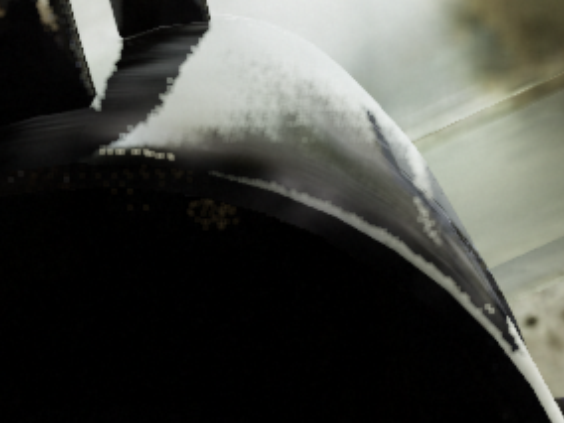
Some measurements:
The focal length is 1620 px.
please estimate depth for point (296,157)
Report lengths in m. 0.145 metres
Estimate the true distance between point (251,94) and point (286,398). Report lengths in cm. 11.4 centimetres
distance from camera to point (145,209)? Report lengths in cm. 29.6 centimetres
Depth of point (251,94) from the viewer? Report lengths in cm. 17.0 centimetres
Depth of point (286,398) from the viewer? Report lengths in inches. 10.8 inches
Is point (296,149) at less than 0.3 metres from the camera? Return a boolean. true
